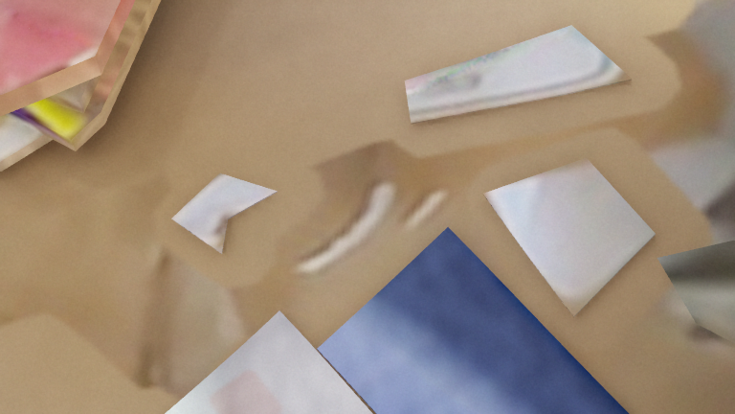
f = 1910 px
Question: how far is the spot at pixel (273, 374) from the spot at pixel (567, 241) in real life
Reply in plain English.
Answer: I get 0.111 m.

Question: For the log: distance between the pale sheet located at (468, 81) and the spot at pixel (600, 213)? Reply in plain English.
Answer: Estimated: 0.072 m.

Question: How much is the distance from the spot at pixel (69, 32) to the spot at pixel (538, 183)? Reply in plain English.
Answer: Straight line: 0.171 m.

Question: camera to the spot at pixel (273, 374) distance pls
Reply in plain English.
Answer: The spot at pixel (273, 374) sits about 0.647 m away.

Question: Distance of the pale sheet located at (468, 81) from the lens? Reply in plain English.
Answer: I'd estimate 0.695 m.

